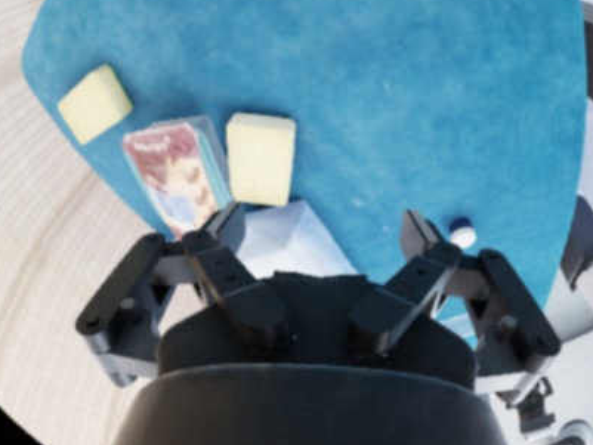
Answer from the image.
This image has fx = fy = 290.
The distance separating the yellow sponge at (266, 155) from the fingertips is 0.164 m.
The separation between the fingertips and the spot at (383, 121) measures 0.179 m.
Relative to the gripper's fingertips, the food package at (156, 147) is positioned 0.168 m to the left, 0.026 m up and 0.101 m forward.
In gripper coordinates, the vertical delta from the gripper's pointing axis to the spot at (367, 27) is 0.130 m up.
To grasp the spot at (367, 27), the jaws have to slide right.
